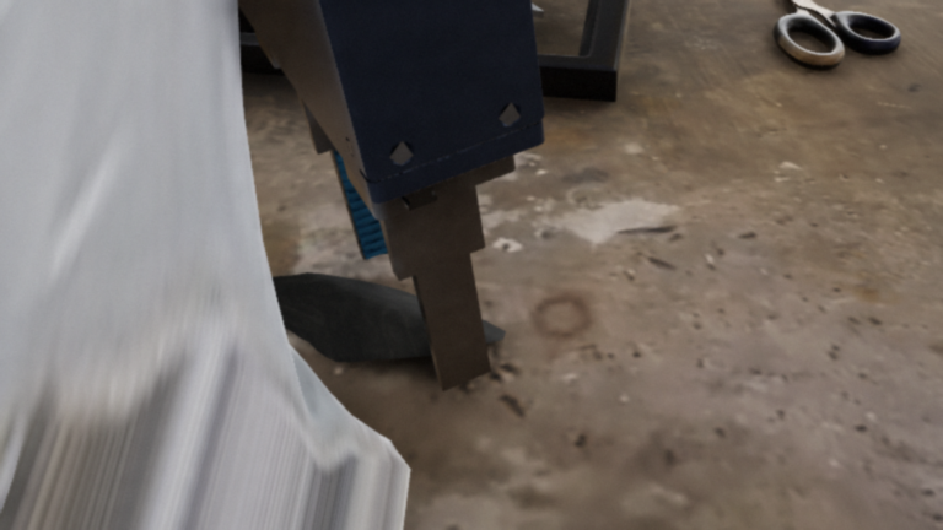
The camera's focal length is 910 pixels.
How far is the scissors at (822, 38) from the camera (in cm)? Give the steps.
Actual size: about 6.5 cm
Edge pixels: (773, 26), (887, 54)
Size in pixels = sqrt((887 - 773)^2 + (54 - 26)^2) = 117 px
Depth = focal length * actual size / size in pixels = 910 * 6.5 / 117 = 50.6 cm
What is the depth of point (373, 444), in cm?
21.1
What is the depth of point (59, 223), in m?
0.117
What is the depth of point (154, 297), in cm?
12.6
